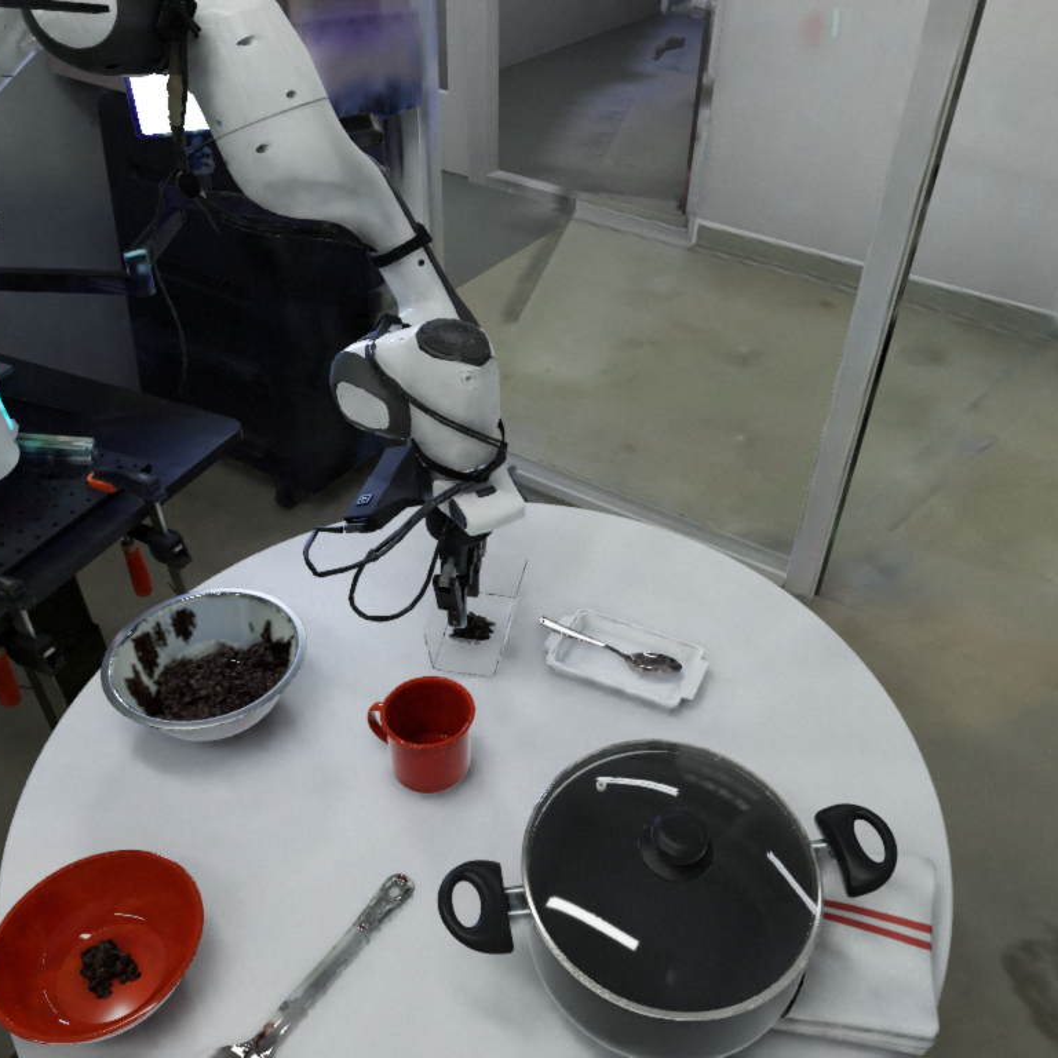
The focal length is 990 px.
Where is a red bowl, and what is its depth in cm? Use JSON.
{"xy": [163, 933], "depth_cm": 85.3}
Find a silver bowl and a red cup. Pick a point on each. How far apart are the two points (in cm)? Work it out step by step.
Silver bowl: at (138, 646), depth ≈ 104.2 cm
Red cup: at (449, 710), depth ≈ 101.6 cm
Gap in the image plane ≈ 33.7 cm
Depth gap = 104.2 - 101.6 = 2.6 cm
Total distance = sqrt(gap in the image plane^2 + depth gap^2) = sqrt(33.7^2 + 2.6^2) = 33.8 cm
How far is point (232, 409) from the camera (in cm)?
241.5
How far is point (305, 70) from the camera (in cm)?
87.2
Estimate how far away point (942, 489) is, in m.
2.731
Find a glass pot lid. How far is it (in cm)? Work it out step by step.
Location: (609, 858)
Edge pixels: (562, 770), (779, 987)
Size in the image = sqrt((779 - 562)^2 + (987 - 770)^2) = 307 px
Physical size ≈ 24.3 cm
Depth = focal length * physical size / size in the image = 990 * 24.3 / 307 = 78.4 cm
